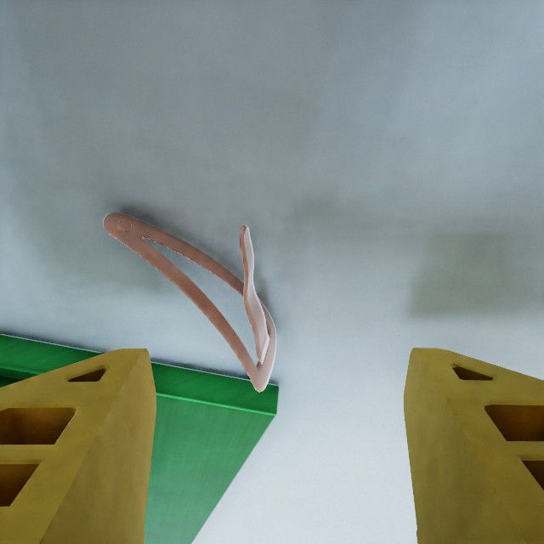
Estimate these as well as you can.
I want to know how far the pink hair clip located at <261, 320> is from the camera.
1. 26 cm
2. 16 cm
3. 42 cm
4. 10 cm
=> 4.
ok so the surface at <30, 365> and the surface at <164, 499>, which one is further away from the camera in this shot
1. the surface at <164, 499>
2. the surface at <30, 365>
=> 1.
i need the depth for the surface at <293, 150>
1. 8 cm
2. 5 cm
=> 1.
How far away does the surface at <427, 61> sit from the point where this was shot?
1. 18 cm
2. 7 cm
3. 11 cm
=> 2.
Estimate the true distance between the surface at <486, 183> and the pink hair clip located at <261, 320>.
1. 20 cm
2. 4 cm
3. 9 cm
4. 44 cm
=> 2.
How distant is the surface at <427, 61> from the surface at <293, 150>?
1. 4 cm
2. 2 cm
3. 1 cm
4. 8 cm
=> 2.
